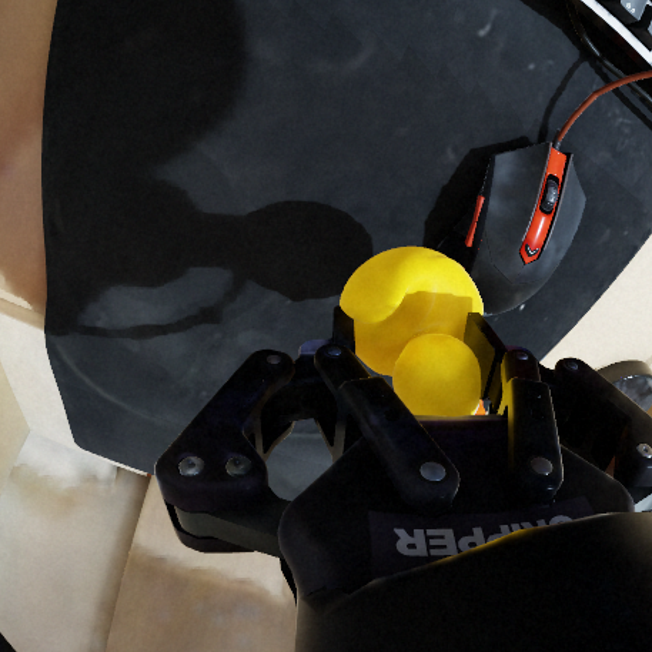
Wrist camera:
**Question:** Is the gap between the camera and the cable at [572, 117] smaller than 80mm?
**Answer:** no

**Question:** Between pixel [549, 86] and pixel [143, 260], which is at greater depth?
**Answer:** pixel [143, 260]

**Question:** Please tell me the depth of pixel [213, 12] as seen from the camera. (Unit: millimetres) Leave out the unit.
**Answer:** 142

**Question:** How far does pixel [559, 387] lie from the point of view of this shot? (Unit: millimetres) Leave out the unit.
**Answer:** 115

